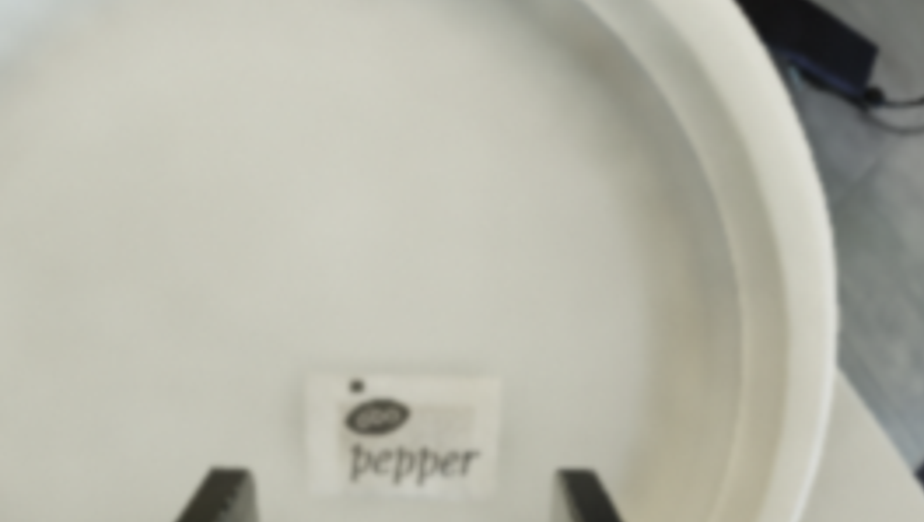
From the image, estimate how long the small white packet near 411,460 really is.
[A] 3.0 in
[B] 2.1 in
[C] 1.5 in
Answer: C
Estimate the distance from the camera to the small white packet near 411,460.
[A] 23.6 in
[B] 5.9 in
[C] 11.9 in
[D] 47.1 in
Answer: B
